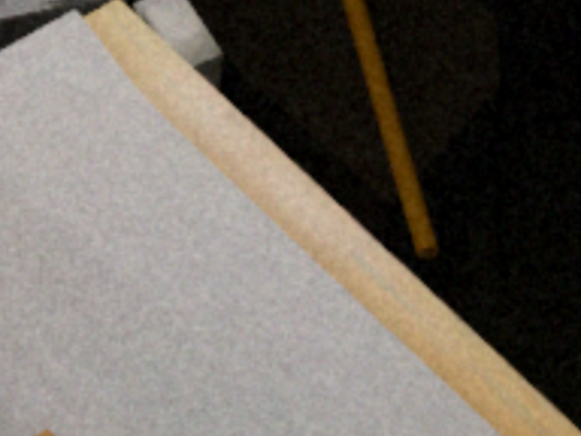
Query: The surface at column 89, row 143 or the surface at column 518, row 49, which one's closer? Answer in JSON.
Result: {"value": "surface at column 89, row 143"}
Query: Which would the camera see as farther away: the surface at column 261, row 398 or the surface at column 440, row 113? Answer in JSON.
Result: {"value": "surface at column 440, row 113"}
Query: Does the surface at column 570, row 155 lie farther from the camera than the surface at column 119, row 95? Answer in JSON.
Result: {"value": true}
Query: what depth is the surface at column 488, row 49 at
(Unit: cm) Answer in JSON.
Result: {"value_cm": 574}
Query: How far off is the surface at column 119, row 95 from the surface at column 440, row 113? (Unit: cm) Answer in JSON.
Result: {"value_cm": 90}
